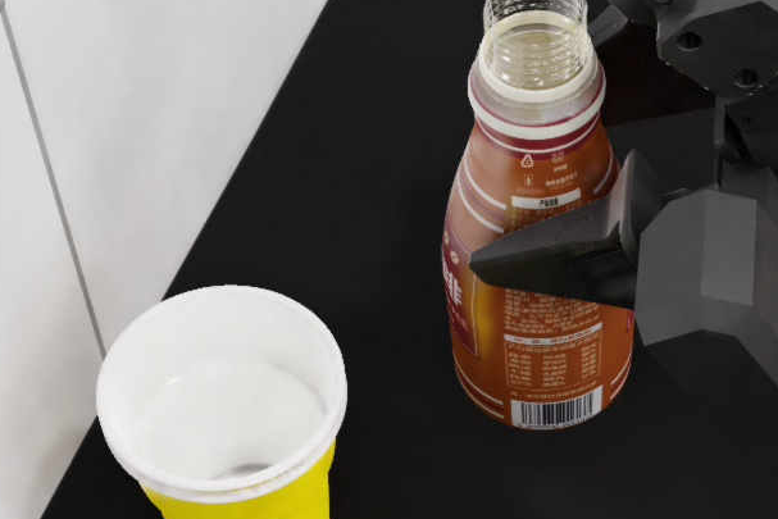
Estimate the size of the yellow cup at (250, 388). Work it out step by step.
Physical size ≈ 7.4 cm
Edge pixels: (96, 388), (344, 388)
Size in the image = 344 − 96 = 248 px
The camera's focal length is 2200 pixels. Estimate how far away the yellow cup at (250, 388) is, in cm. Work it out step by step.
Distance = focal length × physical size ÷ size in the image = 2200 × 7.4 ÷ 248 = 65.6 cm
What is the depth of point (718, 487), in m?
0.731
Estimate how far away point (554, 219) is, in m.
0.601
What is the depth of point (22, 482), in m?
0.716
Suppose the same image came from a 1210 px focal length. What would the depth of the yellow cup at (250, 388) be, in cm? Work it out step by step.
Distance = focal length × physical size ÷ size in the image = 1210 × 7.4 ÷ 248 = 36.1 cm
